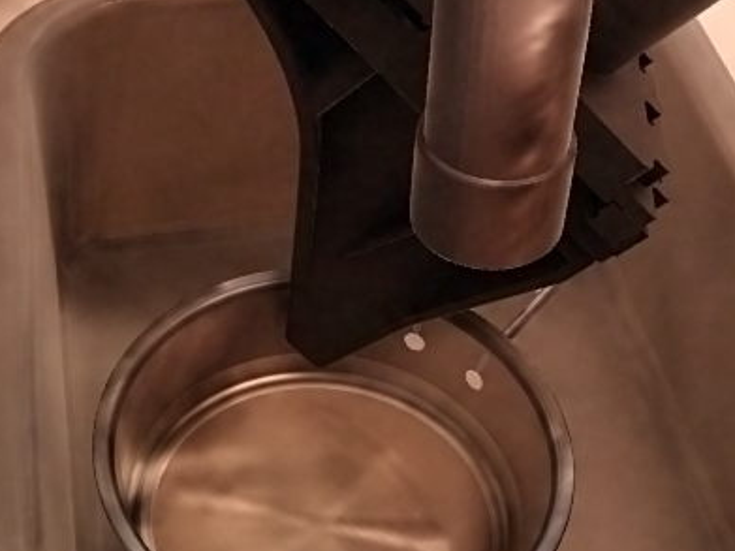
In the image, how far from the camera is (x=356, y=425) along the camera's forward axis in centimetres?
37.0

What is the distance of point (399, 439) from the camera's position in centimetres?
36.9

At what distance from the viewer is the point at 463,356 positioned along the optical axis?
1.190ft

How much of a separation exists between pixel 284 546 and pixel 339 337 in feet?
0.16

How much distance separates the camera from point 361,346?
0.36 metres

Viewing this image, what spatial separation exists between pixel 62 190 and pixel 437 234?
205mm

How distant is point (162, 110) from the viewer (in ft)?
1.39

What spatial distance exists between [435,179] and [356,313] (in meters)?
0.13

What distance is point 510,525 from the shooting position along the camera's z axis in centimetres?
35.4

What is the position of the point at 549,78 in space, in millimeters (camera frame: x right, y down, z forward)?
(24, -27, 218)

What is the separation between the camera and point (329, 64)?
0.991 feet

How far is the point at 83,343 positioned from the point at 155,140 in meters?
0.06

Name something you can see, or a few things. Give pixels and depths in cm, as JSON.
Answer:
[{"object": "silver metal pot", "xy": [258, 493], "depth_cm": 35.4}]

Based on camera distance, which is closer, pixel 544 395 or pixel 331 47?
pixel 331 47

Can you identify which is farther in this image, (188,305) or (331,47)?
(188,305)

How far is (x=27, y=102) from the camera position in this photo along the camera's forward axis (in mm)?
377

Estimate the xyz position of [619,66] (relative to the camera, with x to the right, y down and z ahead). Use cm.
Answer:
(4.7, -3.9, 30.4)

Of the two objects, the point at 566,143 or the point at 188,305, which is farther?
the point at 188,305
